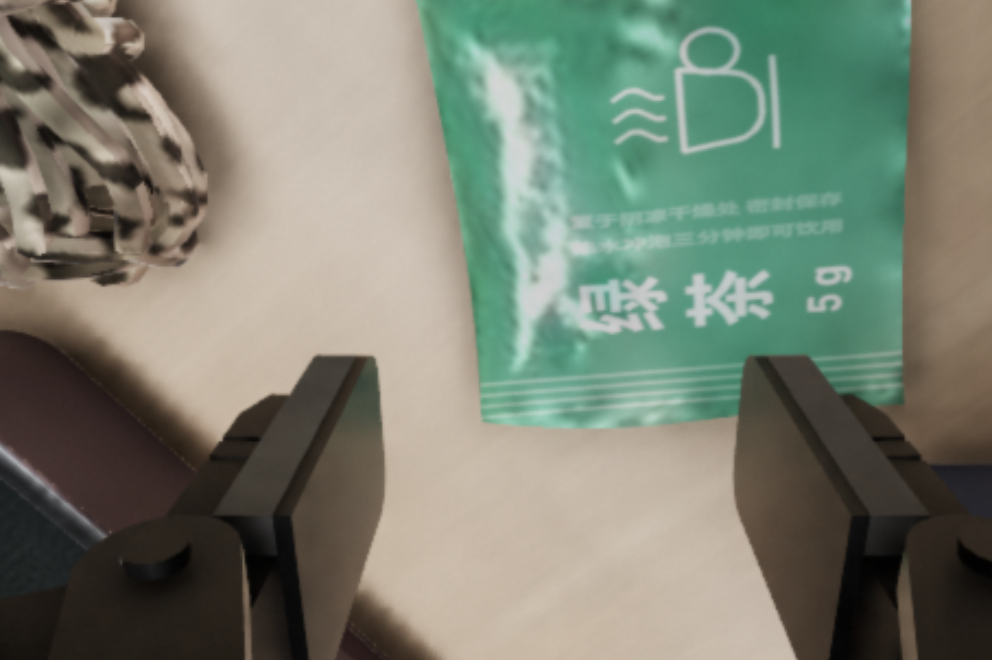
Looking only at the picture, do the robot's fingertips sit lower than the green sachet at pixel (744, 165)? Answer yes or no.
Yes.

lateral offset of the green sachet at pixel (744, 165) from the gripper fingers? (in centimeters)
About 3.6 cm right.

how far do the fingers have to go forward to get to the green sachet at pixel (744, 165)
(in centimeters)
Estimated 6.9 cm.

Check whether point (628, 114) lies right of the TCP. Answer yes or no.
yes

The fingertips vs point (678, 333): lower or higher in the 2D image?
In the 2D image, the fingertips appear lower than point (678, 333).

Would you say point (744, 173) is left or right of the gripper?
Looks like right.

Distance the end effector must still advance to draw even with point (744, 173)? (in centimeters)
It's 6.9 cm.

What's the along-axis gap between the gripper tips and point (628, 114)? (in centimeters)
About 6.9 cm, forward only.

